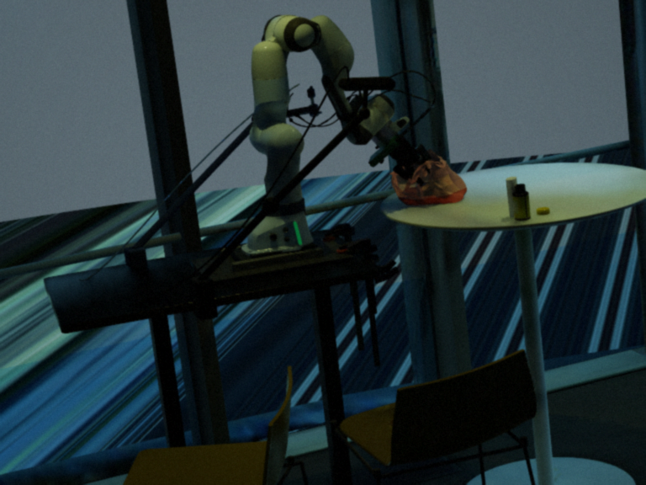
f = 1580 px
- closer: the red plastic bag at pixel (442, 177) or the yellow chair at pixel (193, 467): the yellow chair
- the dark bottle at pixel (521, 194) camera depth: 4.72 meters
- point (484, 381) range from camera: 3.88 meters
